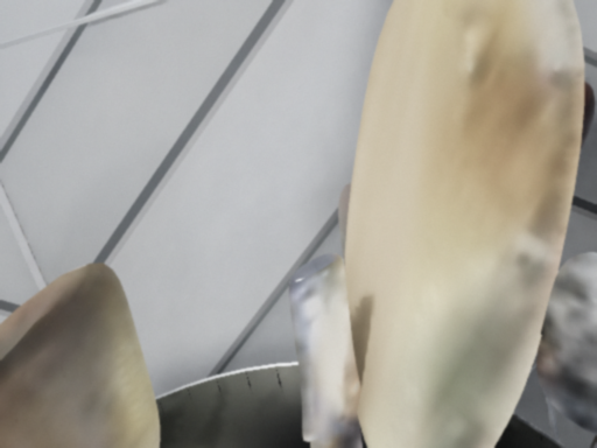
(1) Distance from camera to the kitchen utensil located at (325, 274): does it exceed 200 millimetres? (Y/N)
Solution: Y.
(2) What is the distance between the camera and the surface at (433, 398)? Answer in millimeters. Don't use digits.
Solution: Four hundred twenty-three millimetres.
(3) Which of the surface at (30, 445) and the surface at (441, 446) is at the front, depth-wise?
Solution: The surface at (30, 445).
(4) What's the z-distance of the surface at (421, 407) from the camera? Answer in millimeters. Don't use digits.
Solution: Four hundred twenty-seven millimetres.
